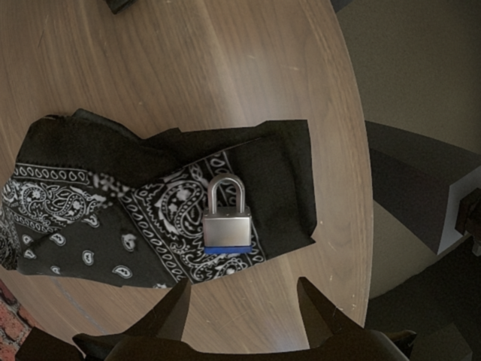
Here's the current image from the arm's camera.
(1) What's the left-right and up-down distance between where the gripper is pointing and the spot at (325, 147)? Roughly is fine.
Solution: 3 in to the right, then 3 in up
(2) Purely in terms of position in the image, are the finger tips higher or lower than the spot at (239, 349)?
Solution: higher
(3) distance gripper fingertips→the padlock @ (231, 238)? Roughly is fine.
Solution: 2 in
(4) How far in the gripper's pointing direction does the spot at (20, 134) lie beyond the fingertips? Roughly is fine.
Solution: 3 in
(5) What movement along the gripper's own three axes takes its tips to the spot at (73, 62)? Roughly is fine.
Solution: 6 in to the left, then 6 in up, then 3 in forward
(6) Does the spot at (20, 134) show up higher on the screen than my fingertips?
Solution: yes
